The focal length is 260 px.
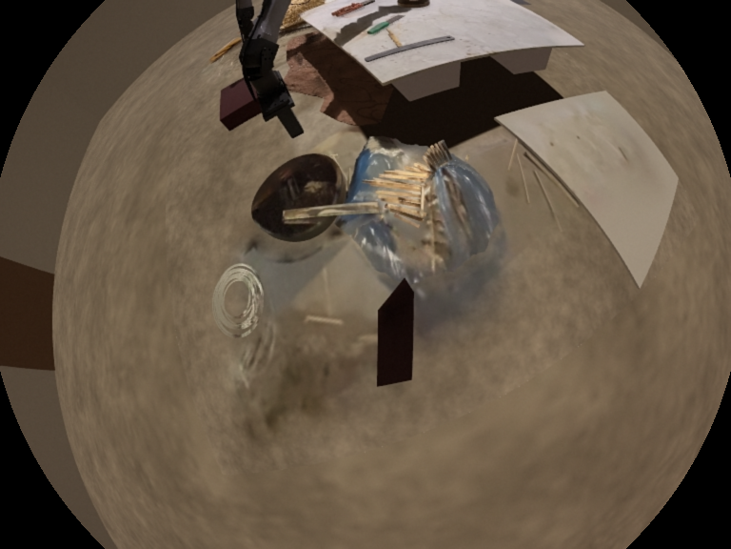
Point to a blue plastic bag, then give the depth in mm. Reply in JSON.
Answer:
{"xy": [415, 239], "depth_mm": 520}

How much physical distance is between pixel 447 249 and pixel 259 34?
0.641 metres

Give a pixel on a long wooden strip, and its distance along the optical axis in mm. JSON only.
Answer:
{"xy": [340, 210], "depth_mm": 551}

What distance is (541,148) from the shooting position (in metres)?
0.521

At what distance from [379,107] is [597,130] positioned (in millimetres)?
705

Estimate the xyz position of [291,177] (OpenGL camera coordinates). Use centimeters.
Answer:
(-18.3, 23.9, -59.7)

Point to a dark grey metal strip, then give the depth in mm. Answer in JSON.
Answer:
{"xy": [378, 56], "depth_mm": 485}

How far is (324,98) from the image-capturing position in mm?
709

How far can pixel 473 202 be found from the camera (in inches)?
19.24

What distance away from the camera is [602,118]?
496 mm

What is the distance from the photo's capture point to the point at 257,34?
0.372 metres

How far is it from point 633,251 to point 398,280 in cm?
63.5

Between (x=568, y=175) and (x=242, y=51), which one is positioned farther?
(x=568, y=175)

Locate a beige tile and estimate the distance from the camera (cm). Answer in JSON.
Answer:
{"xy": [604, 159], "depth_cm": 47.3}

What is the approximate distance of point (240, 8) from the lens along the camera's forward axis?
542 millimetres

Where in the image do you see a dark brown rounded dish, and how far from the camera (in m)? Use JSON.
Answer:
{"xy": [293, 187], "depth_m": 0.589}

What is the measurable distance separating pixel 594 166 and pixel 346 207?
0.694 metres

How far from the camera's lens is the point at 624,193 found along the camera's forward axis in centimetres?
44.2

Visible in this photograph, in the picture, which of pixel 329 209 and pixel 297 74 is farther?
pixel 297 74

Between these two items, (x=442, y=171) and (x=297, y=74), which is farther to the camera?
(x=297, y=74)

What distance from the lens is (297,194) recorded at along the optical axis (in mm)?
583

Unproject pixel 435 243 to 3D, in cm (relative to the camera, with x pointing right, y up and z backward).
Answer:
(14.0, 6.2, -50.7)
